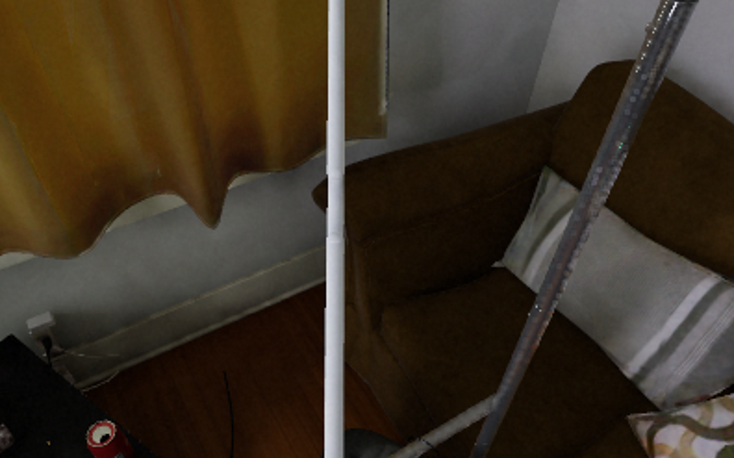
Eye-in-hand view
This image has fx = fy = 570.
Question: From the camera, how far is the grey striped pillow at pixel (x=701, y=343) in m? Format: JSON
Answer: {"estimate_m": 1.21}

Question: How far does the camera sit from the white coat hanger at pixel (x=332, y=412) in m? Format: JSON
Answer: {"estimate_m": 0.19}

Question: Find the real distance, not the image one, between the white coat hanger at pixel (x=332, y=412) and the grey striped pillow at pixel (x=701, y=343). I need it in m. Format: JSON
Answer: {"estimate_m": 1.25}

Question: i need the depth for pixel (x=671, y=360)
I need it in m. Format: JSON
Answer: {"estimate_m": 1.24}

